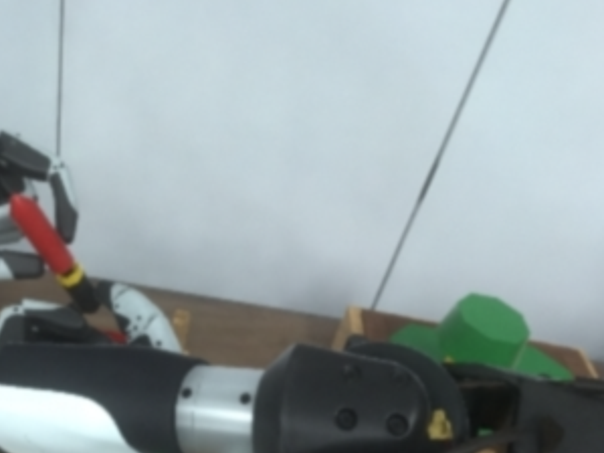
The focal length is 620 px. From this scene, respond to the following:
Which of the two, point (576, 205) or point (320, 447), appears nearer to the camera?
point (320, 447)

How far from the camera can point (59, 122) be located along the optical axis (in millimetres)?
632

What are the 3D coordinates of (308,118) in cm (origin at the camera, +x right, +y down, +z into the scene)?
(0.3, -11.0, 64.1)

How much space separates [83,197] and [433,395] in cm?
53.0

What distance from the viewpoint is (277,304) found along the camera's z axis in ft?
2.566

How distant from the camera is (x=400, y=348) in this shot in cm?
27.9

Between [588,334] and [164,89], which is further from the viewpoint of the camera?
[588,334]

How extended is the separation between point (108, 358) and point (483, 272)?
555 mm

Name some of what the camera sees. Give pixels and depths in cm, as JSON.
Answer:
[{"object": "pen", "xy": [23, 209], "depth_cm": 34.0}]

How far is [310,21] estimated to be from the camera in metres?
0.585

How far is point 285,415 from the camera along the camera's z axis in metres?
0.258

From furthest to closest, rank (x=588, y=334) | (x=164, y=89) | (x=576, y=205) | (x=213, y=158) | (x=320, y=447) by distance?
(x=588, y=334) > (x=576, y=205) > (x=213, y=158) > (x=164, y=89) > (x=320, y=447)

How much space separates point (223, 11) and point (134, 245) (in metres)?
0.301

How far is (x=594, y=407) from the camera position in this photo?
0.256m

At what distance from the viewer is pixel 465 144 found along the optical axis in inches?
26.18

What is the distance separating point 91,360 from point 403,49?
1.422 ft

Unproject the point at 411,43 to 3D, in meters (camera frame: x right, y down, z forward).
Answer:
(0.095, -0.169, 0.603)

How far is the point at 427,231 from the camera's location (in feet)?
2.376
